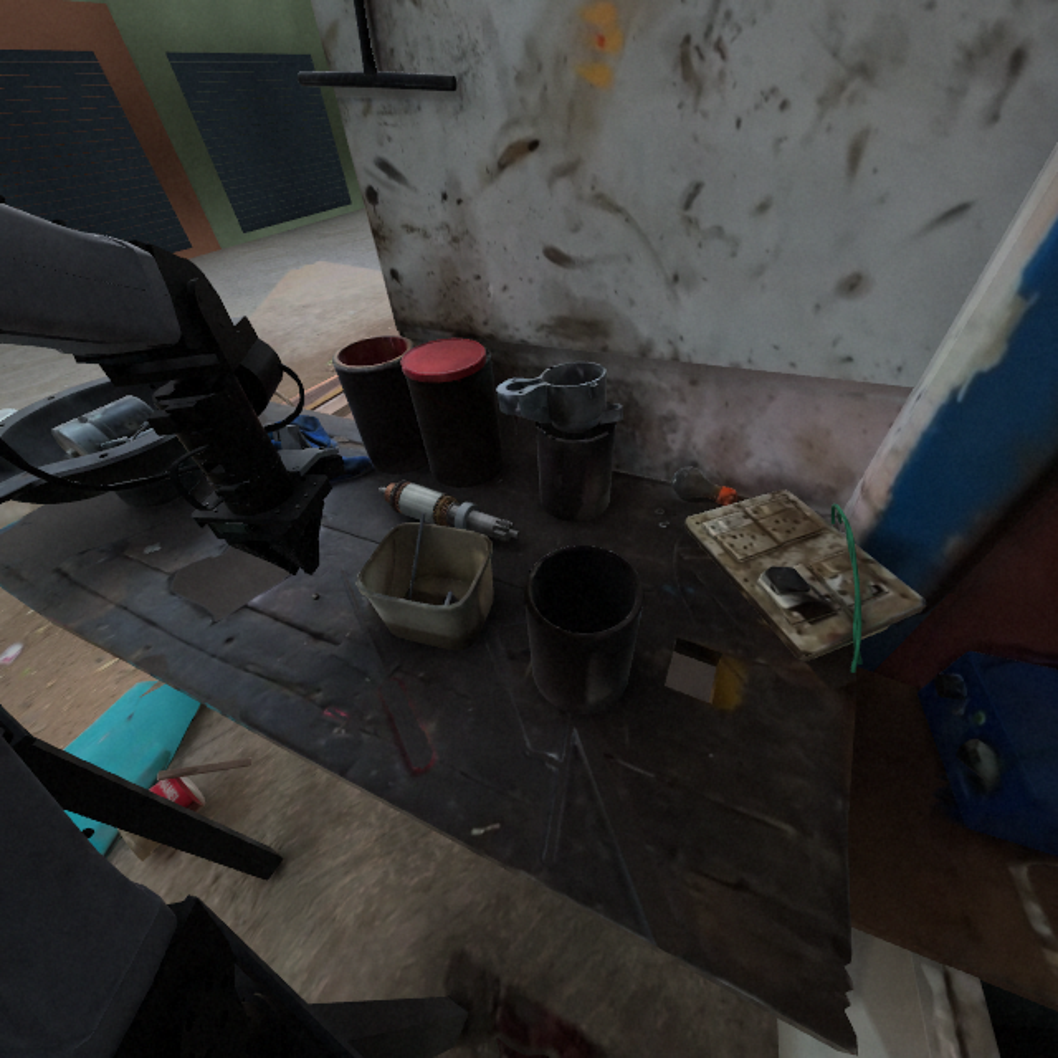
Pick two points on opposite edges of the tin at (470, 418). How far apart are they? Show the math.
Physical span ≈ 10.6 cm
Edges: (421, 431), (497, 411)
Span in pixels = √((497 - 421)² + (431 - 411)²) = 79 px
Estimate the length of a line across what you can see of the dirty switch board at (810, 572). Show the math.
Physical span ≈ 18.3 cm
Edges: (745, 501), (867, 636)
Span in pixels = √((867 - 745)² + (636 - 501)²) = 182 px
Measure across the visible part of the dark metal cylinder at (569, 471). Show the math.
Physical span ≈ 8.9 cm
Edges: (538, 471), (611, 471)
Span in pixels = 611 - 538 = 73 px
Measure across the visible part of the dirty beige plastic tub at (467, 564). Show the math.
Physical span ≈ 13.5 cm
Edges: (361, 570), (492, 596)
Span in pixels = √((492 - 361)² + (596 - 570)²) = 134 px
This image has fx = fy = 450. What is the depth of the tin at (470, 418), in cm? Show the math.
Distance from the camera = focal length × physical span / span in pixels = 450 × 10.6 / 79 = 60.4 cm
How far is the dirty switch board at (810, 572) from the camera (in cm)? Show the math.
Distance from the camera = focal length × physical span / span in pixels = 450 × 18.3 / 182 = 45.2 cm
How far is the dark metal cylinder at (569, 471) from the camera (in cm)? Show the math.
Distance from the camera = focal length × physical span / span in pixels = 450 × 8.9 / 73 = 54.9 cm
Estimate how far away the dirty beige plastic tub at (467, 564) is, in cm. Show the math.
Distance from the camera = focal length × physical span / span in pixels = 450 × 13.5 / 134 = 45.3 cm
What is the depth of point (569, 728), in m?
0.398
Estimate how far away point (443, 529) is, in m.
0.474
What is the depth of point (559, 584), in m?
0.407
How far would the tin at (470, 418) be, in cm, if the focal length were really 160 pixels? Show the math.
Distance from the camera = focal length × physical span / span in pixels = 160 × 10.6 / 79 = 21.5 cm
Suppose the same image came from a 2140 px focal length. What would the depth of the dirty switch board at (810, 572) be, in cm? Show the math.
Distance from the camera = focal length × physical span / span in pixels = 2140 × 18.3 / 182 = 215.2 cm
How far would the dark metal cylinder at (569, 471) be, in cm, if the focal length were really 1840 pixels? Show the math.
Distance from the camera = focal length × physical span / span in pixels = 1840 × 8.9 / 73 = 224.3 cm
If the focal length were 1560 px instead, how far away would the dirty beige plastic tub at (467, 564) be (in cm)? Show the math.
Distance from the camera = focal length × physical span / span in pixels = 1560 × 13.5 / 134 = 157.2 cm
